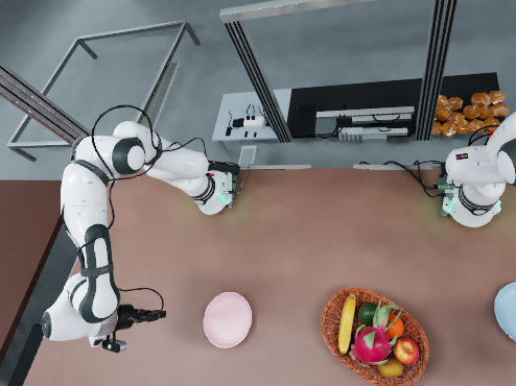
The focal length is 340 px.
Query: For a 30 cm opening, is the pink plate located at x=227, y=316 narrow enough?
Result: yes
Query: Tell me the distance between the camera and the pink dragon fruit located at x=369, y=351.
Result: roughly 106.2 cm
